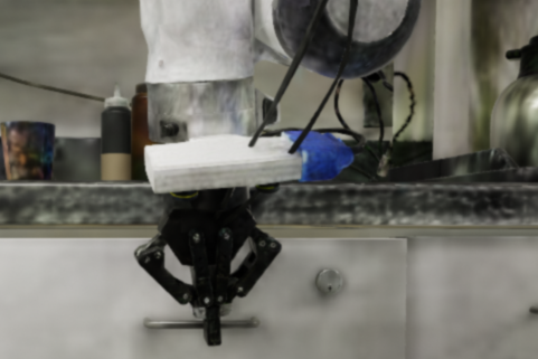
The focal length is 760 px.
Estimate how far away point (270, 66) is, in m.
1.359
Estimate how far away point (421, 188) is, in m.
0.767
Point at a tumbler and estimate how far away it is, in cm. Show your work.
Pixel: (37, 140)
Edge pixels: (3, 150), (53, 150)
Size in the image = 53 - 3 = 50 px
Actual size ≈ 7.8 cm
Depth = focal length × actual size / size in the image = 760 × 7.8 / 50 = 118.6 cm
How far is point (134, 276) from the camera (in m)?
0.715
